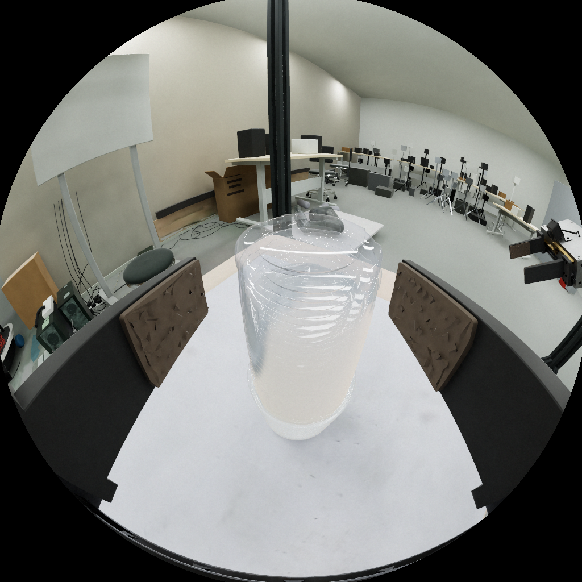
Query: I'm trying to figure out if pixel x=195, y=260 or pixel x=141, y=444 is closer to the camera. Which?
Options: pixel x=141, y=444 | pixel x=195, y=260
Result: pixel x=195, y=260
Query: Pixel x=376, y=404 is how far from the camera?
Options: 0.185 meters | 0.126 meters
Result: 0.185 meters
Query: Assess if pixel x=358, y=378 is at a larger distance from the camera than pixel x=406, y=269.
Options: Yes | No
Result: Yes
